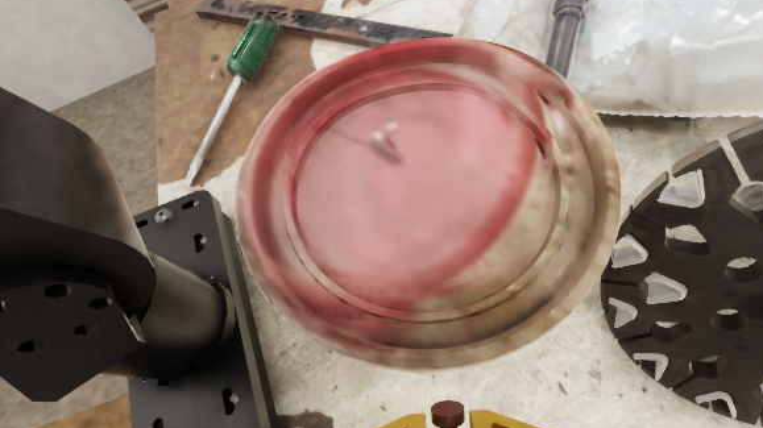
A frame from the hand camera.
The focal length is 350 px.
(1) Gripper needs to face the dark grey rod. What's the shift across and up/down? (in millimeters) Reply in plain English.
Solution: Getting the TCP in line with the dark grey rod takes 95 mm right and 147 mm up.
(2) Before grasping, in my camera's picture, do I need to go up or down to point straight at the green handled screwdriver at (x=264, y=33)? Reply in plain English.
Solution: Pointing the TCP at the green handled screwdriver means moving it in the image up.
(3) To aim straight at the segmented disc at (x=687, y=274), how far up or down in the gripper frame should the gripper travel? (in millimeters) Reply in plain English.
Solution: In the gripper's frame, the segmented disc sits relative to its pointing line, up or down, at 7 mm up.
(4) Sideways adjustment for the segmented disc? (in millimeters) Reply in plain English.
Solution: With respect to the gripper tips, the lateral displacement of the segmented disc is 116 mm right.
